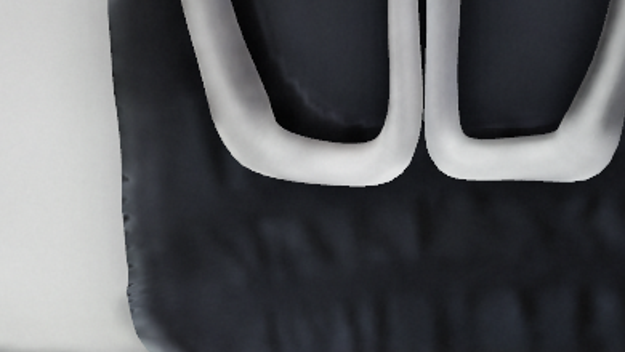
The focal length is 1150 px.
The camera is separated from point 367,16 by 144 mm.
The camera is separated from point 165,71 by 149 mm.
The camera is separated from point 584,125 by 142 mm.
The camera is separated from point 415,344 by 166 mm.
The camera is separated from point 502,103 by 147 mm.
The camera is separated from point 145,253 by 162 mm.
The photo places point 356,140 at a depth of 151 mm.
